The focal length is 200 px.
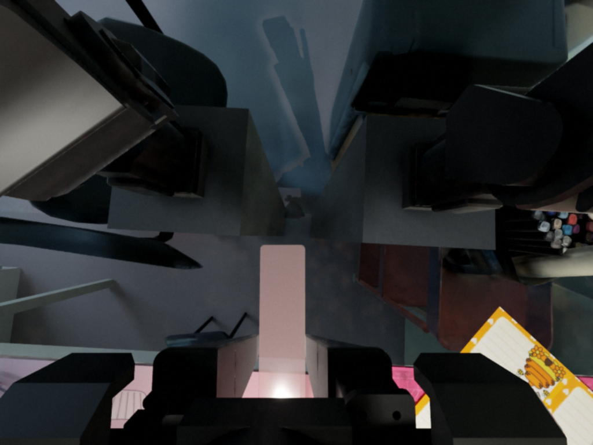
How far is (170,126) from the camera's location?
0.543ft

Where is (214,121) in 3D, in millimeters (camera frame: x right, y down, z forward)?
(-90, -111, 222)

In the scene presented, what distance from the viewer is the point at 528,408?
6.4 centimetres

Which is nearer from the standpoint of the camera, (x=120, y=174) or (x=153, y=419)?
(x=153, y=419)

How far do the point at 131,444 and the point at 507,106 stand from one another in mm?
213

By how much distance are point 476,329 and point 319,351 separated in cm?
50.3

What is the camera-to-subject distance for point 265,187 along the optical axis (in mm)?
364

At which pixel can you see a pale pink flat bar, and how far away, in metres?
(286, 331), 0.153 metres

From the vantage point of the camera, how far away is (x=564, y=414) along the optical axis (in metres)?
0.199

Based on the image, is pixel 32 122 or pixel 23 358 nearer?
pixel 32 122

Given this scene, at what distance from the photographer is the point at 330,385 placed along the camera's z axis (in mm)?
90

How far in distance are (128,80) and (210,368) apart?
133 mm

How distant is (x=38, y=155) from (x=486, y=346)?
1.145ft

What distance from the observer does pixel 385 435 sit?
7.1 centimetres

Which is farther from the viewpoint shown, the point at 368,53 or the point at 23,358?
the point at 368,53

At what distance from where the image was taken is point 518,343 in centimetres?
20.3

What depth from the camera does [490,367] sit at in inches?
3.03

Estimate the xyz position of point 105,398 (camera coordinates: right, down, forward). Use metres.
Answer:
(-0.063, 0.058, 0.067)
